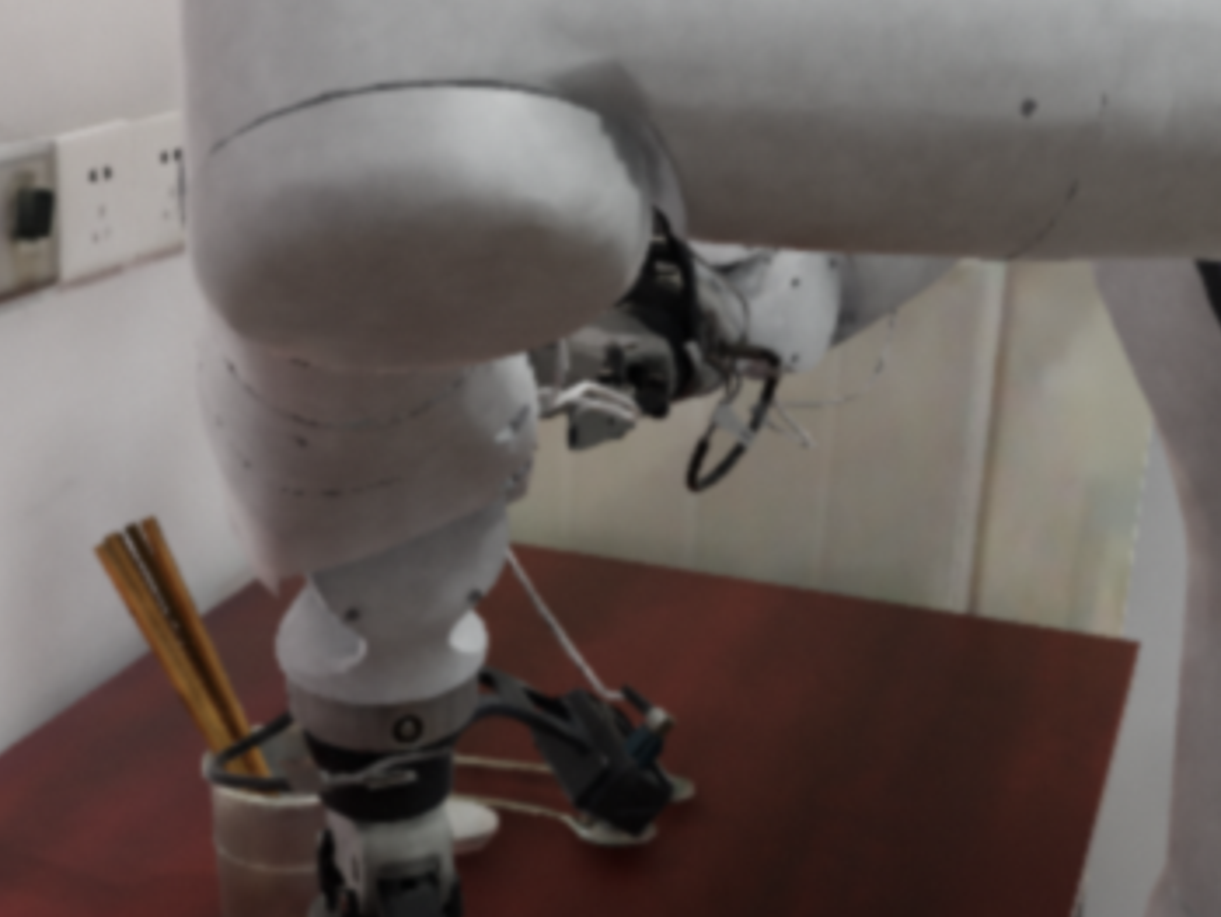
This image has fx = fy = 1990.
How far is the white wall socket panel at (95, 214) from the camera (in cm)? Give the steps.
Physical size ≈ 8.8 cm
Edge pixels: (92, 125), (98, 271)
Size in pixels = sqrt((98 - 92)^2 + (271 - 125)^2) = 146 px
Distance = focal length * physical size / size in pixels = 1990 * 8.8 / 146 = 119.9 cm
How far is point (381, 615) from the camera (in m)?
0.711
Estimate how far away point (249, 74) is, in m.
0.400
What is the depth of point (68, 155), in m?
1.171
